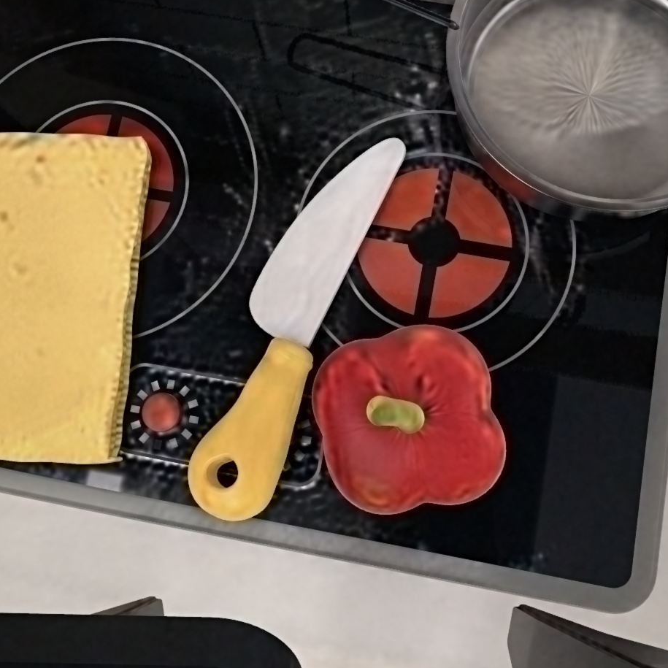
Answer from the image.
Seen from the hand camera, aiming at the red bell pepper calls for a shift up.
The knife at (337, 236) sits 0.12 meters from the gripper's fingertips.
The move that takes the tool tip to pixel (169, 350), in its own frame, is 0.06 meters left, 0.01 meters up and 0.09 meters forward.
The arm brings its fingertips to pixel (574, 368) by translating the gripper 0.07 meters right, 0.01 meters up and 0.09 meters forward.
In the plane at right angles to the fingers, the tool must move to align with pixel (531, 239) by 0.06 meters right and 0.04 meters up.
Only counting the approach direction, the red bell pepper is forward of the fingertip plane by 0.03 meters.
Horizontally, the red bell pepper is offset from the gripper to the right.
